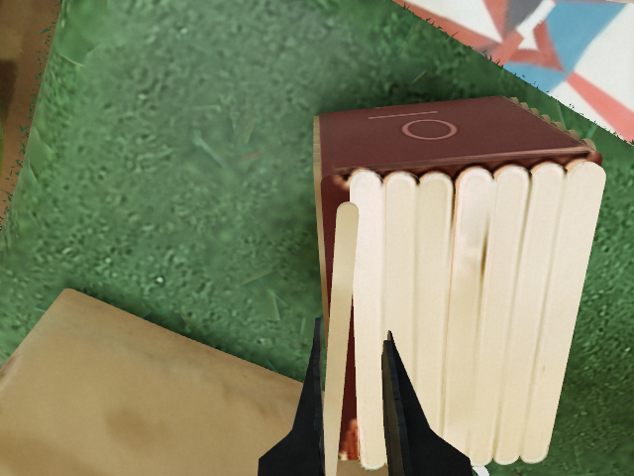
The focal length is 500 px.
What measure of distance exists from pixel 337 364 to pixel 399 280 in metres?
0.03

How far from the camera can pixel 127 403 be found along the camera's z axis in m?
0.19

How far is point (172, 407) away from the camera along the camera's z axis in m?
0.20

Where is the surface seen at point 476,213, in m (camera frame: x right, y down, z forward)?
(0.042, -0.006, 0.131)

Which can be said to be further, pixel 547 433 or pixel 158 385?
pixel 158 385

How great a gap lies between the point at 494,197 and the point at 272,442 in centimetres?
14.5

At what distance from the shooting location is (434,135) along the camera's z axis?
151 mm

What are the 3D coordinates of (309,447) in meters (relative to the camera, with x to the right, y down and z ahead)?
(-0.001, 0.040, 0.094)

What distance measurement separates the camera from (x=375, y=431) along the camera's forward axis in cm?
16.7

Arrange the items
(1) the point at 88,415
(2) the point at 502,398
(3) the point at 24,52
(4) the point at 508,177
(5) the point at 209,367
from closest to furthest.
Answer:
(4) the point at 508,177, (2) the point at 502,398, (1) the point at 88,415, (5) the point at 209,367, (3) the point at 24,52

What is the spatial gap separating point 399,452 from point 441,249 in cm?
5.9

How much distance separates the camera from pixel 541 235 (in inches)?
5.27

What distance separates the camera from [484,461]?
17.4 centimetres

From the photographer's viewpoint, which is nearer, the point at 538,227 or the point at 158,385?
the point at 538,227

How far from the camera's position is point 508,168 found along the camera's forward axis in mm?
127

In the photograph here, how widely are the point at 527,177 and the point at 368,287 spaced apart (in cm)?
5.1

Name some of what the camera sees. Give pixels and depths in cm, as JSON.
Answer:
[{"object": "narrow beige wooden stick", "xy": [339, 286], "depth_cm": 13.9}]

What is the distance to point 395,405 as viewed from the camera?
0.10 m
